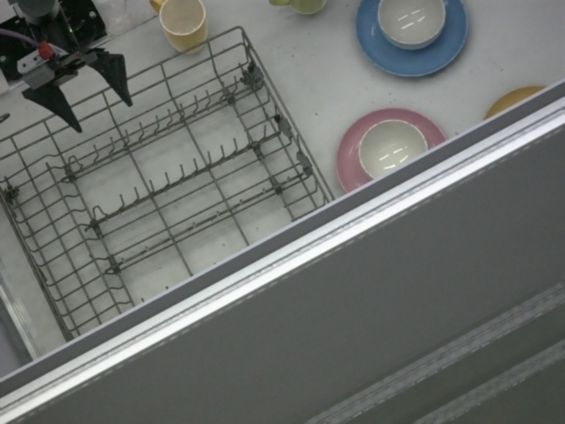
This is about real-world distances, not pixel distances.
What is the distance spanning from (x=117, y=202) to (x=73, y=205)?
0.252 ft

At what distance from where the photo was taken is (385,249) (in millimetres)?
2221

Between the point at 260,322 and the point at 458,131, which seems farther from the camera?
the point at 458,131

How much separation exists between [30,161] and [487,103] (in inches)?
31.60

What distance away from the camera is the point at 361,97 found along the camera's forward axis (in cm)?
297.1

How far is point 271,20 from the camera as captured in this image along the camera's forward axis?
3031mm

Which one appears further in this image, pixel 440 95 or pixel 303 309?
pixel 440 95

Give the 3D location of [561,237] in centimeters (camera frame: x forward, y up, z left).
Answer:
(265.8, -4.0, -43.6)

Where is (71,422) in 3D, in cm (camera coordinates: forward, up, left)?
(219.5, -27.2, 27.2)

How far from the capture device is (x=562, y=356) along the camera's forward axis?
133.40 inches

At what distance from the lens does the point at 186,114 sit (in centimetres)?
298.3

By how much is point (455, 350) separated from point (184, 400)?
0.670 m

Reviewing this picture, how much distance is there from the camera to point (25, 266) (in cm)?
291.0

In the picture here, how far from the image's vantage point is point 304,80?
2989mm

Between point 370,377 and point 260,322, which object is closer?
point 260,322

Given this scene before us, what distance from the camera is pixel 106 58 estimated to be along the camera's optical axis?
254.3cm

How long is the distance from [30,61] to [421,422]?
1.258m
